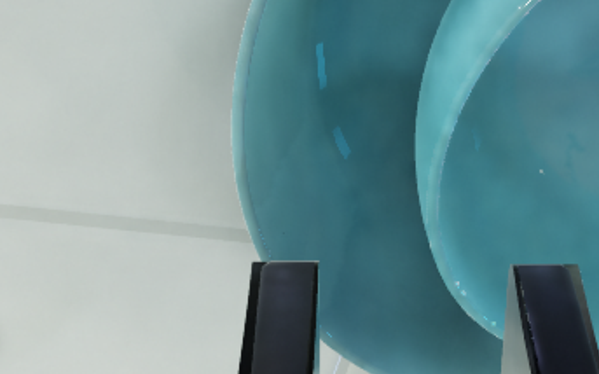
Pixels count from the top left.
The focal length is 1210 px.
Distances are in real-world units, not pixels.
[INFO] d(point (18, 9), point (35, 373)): 0.084m.
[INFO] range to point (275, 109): 0.212m.
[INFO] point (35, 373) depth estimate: 0.261m.
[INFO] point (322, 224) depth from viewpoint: 0.227m.
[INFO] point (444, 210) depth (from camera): 0.223m.
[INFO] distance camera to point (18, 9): 0.218m.
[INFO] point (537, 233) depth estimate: 0.245m.
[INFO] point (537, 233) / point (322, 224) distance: 0.048m.
